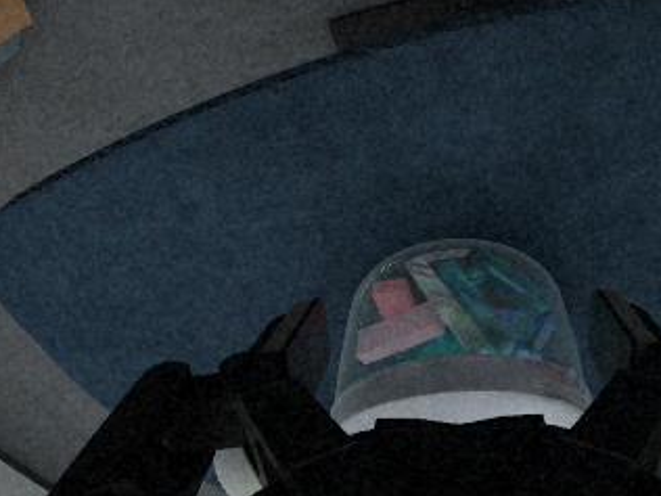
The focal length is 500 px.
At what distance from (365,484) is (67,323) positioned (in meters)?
0.284

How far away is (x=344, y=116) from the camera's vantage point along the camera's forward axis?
0.164 m

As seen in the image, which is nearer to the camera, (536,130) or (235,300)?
(536,130)

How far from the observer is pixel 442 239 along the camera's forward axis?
194mm

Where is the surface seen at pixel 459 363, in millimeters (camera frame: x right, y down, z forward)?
(37, 34, 142)

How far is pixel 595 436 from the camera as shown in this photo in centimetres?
6.3

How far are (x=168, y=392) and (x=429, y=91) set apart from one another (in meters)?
0.116

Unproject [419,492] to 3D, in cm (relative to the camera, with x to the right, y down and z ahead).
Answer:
(1.2, 3.6, 6.7)

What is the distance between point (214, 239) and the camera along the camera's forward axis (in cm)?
21.4

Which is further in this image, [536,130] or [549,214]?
[549,214]

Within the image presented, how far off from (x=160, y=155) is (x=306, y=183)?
0.198 ft

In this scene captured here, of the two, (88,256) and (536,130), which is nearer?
(536,130)

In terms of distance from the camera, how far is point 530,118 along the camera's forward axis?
151 mm

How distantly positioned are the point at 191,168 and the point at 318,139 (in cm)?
5.4

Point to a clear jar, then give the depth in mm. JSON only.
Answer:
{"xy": [511, 312], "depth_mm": 157}

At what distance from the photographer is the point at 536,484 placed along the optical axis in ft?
0.176

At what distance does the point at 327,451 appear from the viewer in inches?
2.80

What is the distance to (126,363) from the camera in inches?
11.95
